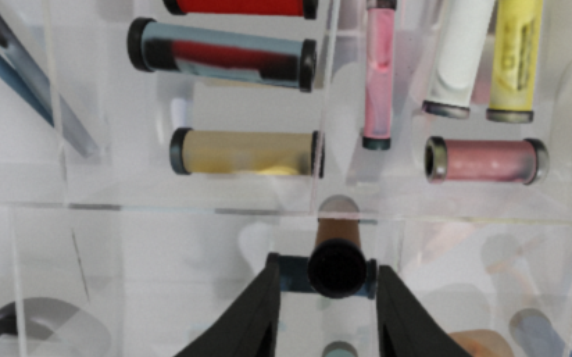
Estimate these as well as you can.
- How far away does the yellow cylinder at (517, 36) sit from the point where this was shot?
- 12.3 cm, roughly.
- Taking 24 cm as the threshold, is the pink thread spool at (490, 153) beyond it from the camera? Yes or no?
- No.
- camera to the spot at (221, 167) distance pls
- Maybe 15.0 cm.
- What's the straight distance from the brown thread spool at (342, 274) over to the white cylinder at (460, 54)?
- Somewhere around 8.9 cm.
- Q: distance between the pink thread spool at (490, 153) and the translucent blue-grey cylinder at (288, 65)?
- It comes to 8.4 cm.
- Check whether the spot at (32, 99) lies at a greater depth than the white cylinder at (460, 54). Yes or no?
- Yes.
